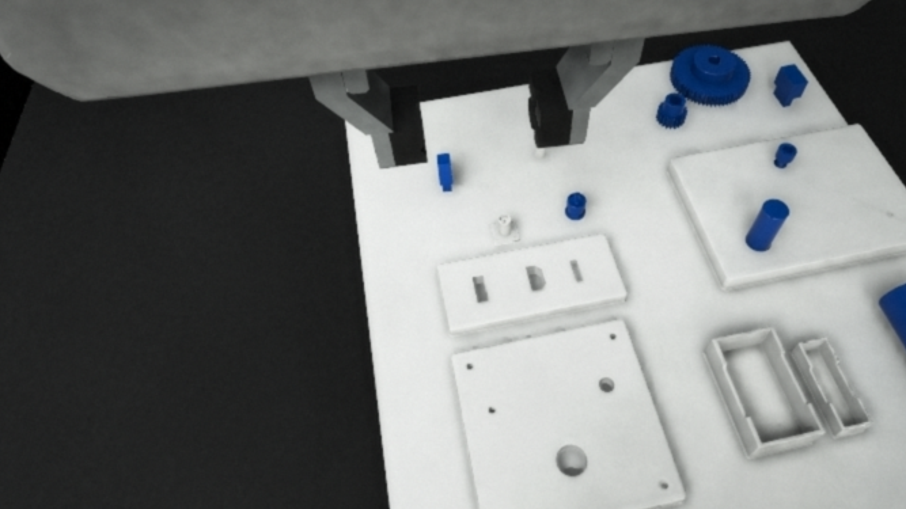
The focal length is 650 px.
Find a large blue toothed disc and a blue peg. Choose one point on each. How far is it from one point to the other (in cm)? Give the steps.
Large blue toothed disc: at (711, 72), depth ≈ 51.1 cm
Blue peg: at (772, 208), depth ≈ 40.3 cm
Offset in the image plane ≈ 11.2 cm
Depth offset = 51.1 − 40.3 = 10.8 cm
Total distance = √(offset in the image plane² + depth offset²) = √(11.2² + 10.8²) = 15.6 cm
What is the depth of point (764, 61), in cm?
54.7
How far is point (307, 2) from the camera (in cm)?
13.2
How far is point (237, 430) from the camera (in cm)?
38.9
